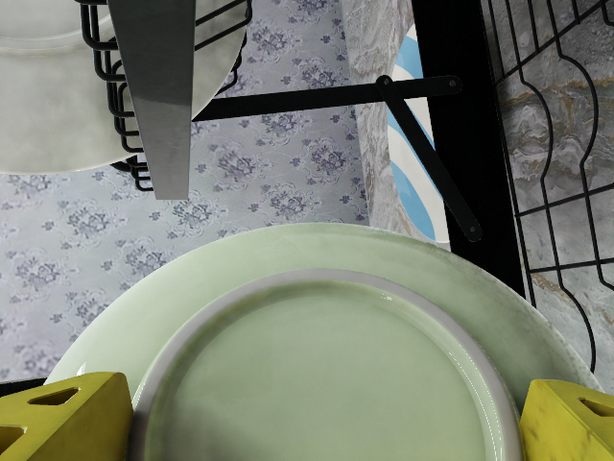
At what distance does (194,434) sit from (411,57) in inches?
19.14

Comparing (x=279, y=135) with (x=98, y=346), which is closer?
(x=98, y=346)

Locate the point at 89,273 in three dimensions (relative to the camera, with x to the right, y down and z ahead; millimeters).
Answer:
(-275, 54, 694)

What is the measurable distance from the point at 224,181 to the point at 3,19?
0.523m

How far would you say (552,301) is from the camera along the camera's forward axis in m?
0.372

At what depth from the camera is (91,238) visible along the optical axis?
2.289ft

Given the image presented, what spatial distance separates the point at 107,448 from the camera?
0.294ft

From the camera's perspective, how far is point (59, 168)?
23.2cm

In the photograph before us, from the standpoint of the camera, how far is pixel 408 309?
11.5cm

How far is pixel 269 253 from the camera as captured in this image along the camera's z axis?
13.0cm

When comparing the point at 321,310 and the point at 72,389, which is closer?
the point at 72,389

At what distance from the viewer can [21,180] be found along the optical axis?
27.01 inches

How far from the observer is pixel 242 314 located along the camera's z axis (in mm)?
116

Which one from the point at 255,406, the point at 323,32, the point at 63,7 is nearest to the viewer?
the point at 255,406

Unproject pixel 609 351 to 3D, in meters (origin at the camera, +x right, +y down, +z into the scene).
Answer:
(0.179, 0.071, 0.325)

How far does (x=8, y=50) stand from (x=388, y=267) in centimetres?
18.0

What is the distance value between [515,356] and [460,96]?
0.281 meters
